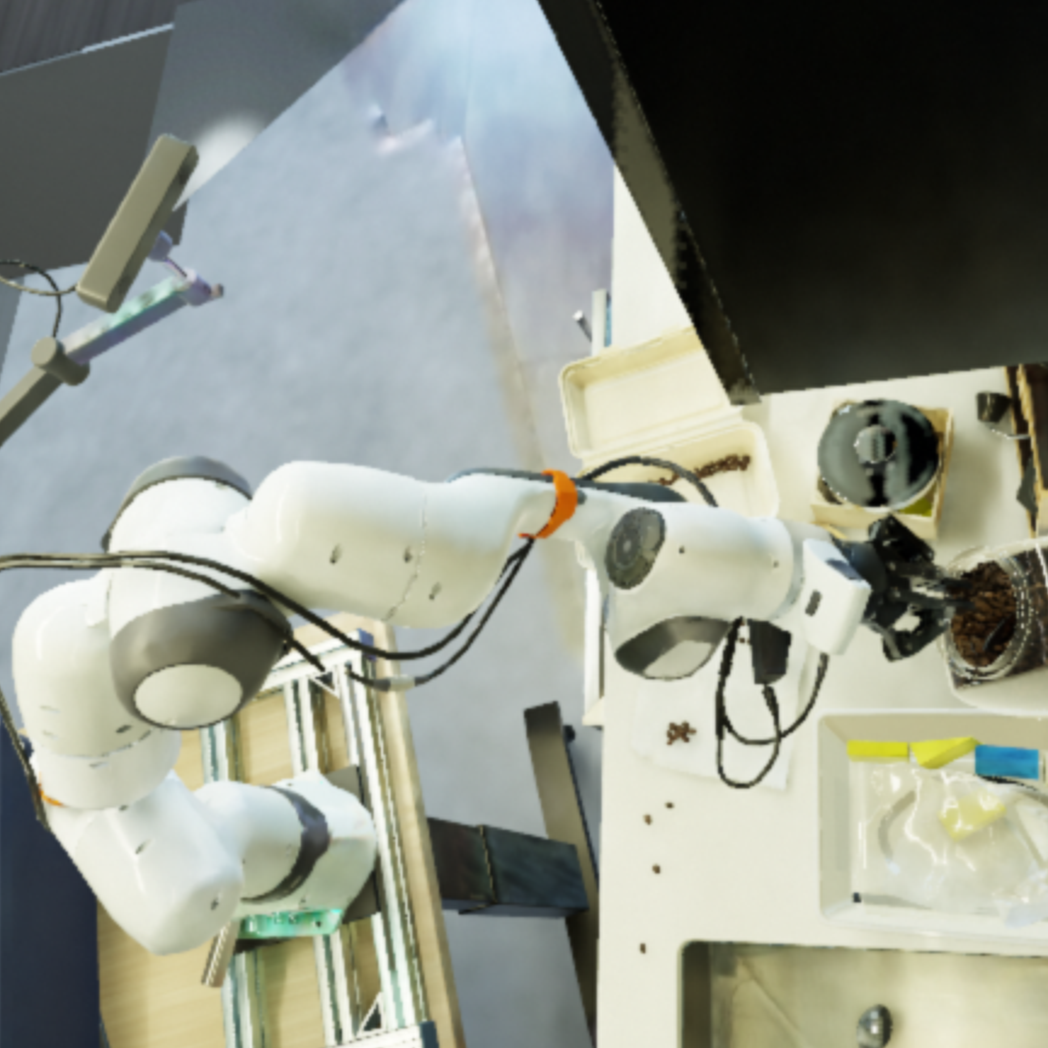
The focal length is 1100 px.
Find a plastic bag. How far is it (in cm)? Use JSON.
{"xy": [910, 864], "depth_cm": 106.0}
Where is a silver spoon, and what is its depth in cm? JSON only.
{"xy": [876, 1037], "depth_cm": 119.0}
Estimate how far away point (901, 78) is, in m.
0.41
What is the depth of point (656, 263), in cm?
145.5
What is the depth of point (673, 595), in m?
0.86
